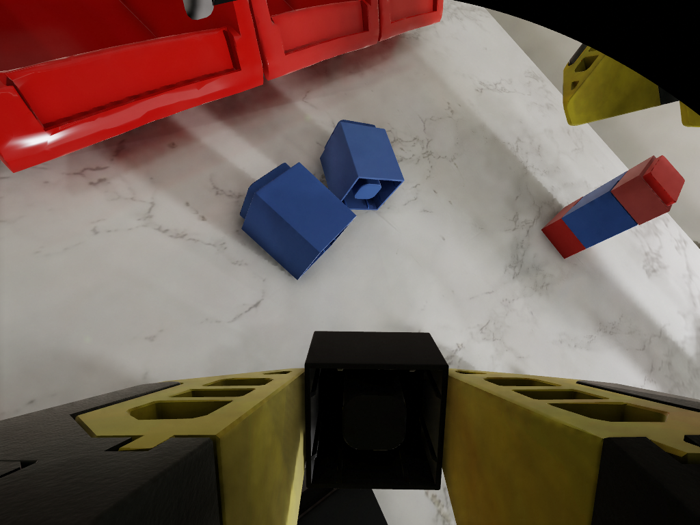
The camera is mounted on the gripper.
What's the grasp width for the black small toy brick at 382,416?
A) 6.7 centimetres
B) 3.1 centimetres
B) 3.1 centimetres

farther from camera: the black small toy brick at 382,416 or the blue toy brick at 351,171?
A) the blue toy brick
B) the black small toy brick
A) the blue toy brick

